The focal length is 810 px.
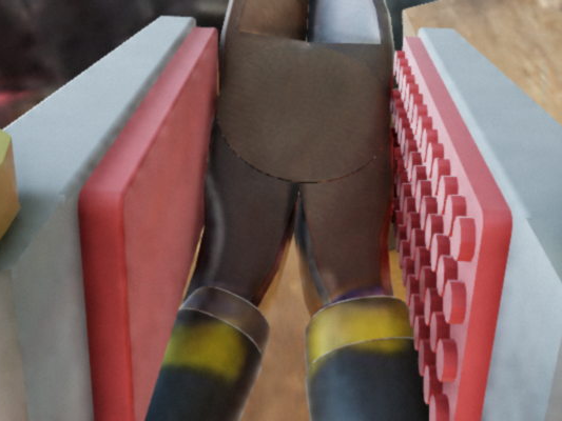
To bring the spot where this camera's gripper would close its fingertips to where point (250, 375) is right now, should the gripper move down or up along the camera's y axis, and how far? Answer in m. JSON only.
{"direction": "down", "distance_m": 0.030}

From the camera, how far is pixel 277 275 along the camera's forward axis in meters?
0.09

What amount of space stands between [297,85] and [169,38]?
0.02 m

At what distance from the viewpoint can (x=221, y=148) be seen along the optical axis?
97mm

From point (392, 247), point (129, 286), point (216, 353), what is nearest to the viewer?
point (129, 286)

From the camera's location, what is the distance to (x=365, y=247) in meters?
0.09

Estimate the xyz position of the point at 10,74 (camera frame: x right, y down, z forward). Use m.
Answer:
(-0.066, -0.033, 0.198)

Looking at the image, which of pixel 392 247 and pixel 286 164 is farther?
pixel 392 247

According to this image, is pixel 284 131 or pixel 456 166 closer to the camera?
pixel 456 166

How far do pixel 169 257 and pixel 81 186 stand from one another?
20 mm

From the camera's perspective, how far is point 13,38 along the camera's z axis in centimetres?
19.4

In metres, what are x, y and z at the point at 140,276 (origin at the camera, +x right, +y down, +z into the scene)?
(-0.011, 0.005, 0.061)

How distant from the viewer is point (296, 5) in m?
0.12

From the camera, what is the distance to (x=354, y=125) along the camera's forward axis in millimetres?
100

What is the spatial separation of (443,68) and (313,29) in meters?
0.04

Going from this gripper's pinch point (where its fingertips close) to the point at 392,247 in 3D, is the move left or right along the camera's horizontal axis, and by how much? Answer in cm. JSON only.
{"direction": "right", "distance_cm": 2.3}

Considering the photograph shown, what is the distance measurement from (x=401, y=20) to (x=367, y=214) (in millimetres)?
187

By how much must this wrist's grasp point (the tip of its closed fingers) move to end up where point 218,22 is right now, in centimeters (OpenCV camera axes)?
(-1.9, -3.7, 10.5)

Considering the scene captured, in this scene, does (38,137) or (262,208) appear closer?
(38,137)

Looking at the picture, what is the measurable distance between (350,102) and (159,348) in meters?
0.04

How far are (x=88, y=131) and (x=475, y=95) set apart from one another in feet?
0.12

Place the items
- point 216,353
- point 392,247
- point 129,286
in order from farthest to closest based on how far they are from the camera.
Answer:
point 392,247 → point 216,353 → point 129,286

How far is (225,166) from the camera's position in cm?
9.6

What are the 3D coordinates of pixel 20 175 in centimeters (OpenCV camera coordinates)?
(-1.7, -0.2, 5.4)

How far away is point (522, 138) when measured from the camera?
6.4 cm

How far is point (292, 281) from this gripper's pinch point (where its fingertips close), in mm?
57

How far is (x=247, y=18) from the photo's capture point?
0.360 feet
